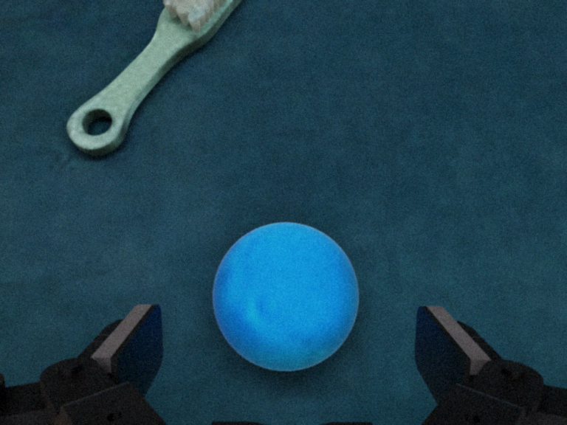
Suppose you drive the end effector forward by 7 inches. Would you still come up short of the light green brush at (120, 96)? Answer yes or no.
no

Work out how far left or right the light green brush is from the claw. Measure in inches. No need to be exact. Use signs: + is right.
-4

aligned with the surface at (433, 238) within 2 inches? Answer yes or no.
no

What's the depth of the blue ball in this frame? Measure in inches. No need to be exact.
6

Left/right offset of the surface at (165, 8) with respect to the end effector? Measure in inches. No need to be exact. Use signs: + is right.
-3

